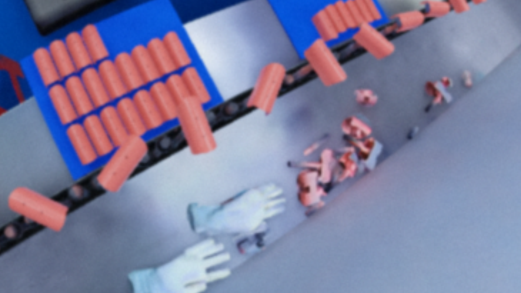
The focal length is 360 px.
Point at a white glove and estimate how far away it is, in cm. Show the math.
Pixel: (243, 212)
Edge pixels: (190, 225), (285, 199)
Span in the image = √((285 - 190)² + (225 - 199)²) = 98 px
True span ≈ 20.0 cm
Distance = focal length × true span / span in the image = 360 × 20.0 / 98 = 73.5 cm
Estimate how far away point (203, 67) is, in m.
0.73
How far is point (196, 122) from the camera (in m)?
0.47
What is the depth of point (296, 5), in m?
0.82
